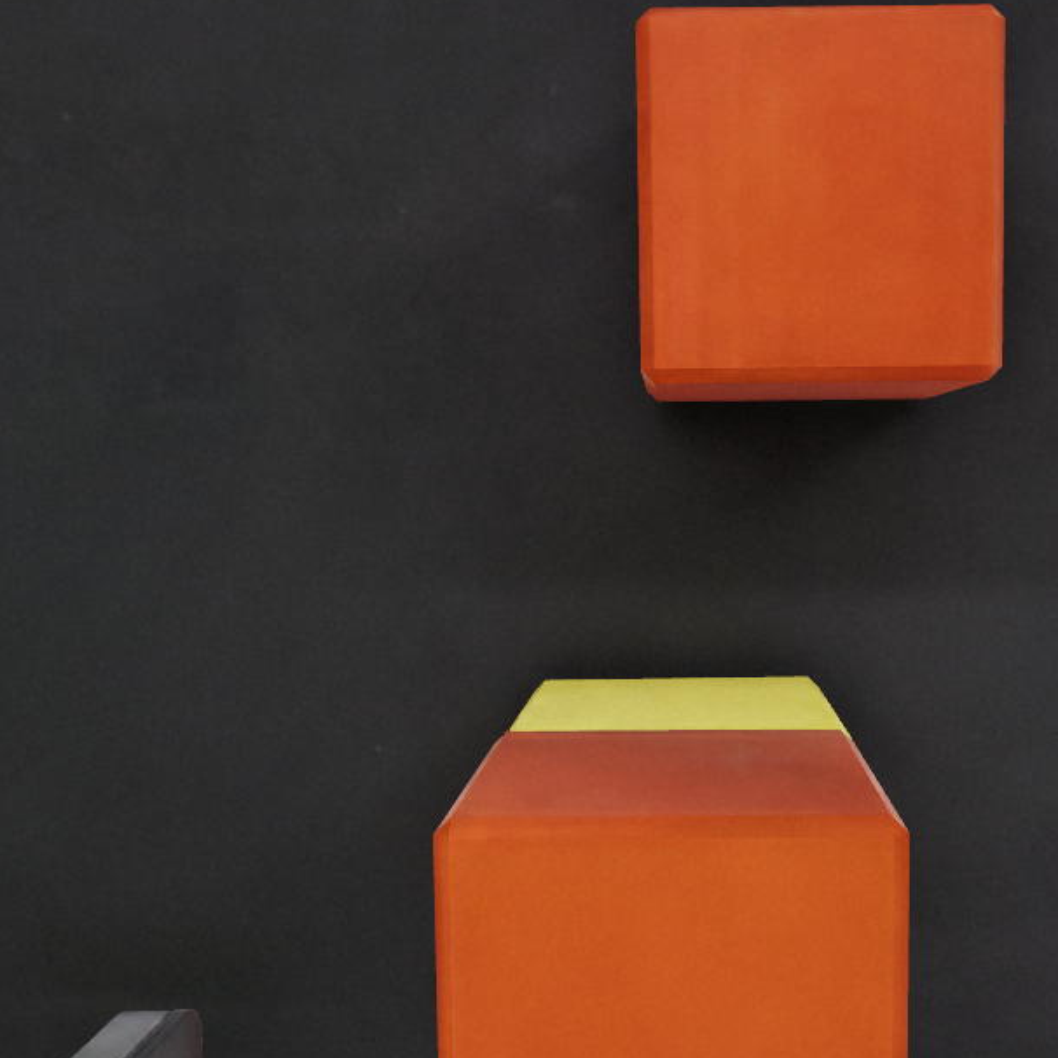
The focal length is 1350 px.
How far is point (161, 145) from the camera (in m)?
0.232
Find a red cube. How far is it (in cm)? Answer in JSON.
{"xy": [660, 922], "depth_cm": 14.0}
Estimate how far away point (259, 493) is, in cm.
23.7
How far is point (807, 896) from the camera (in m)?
0.140
